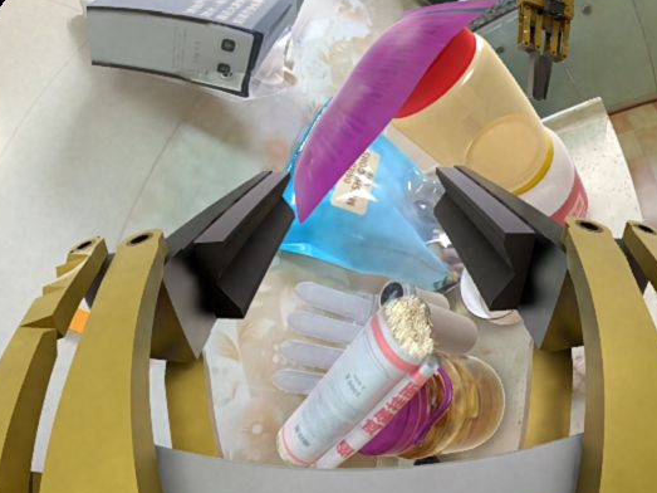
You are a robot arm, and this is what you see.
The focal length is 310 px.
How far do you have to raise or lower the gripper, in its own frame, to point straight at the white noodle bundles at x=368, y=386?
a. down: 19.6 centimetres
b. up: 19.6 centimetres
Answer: a
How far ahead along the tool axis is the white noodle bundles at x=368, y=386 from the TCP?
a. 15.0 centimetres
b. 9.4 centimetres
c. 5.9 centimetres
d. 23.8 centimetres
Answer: c
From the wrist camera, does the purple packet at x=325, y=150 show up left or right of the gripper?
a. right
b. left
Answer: b
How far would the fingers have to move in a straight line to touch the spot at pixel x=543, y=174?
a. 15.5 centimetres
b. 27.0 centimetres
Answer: b
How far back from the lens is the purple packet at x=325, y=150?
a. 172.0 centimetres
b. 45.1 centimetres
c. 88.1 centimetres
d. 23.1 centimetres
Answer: d
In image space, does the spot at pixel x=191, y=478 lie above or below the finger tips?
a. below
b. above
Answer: a
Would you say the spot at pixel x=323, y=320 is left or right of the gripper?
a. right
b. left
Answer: b
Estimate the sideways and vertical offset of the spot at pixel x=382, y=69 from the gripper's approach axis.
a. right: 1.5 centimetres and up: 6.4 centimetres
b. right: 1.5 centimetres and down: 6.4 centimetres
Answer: a
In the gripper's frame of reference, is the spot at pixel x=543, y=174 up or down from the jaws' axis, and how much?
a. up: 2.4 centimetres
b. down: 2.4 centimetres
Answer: b
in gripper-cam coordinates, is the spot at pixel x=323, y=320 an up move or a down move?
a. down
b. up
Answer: a
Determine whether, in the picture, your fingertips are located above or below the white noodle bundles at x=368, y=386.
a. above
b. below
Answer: a
